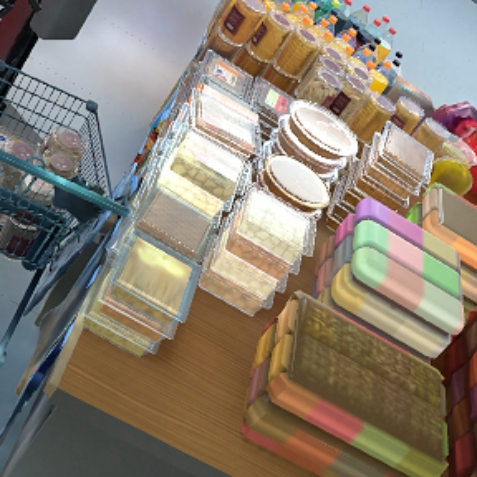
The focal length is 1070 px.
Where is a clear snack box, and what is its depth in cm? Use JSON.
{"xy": [217, 113], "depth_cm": 311.4}
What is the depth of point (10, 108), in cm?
425.9
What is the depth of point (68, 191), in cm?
285.1
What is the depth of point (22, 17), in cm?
382.9
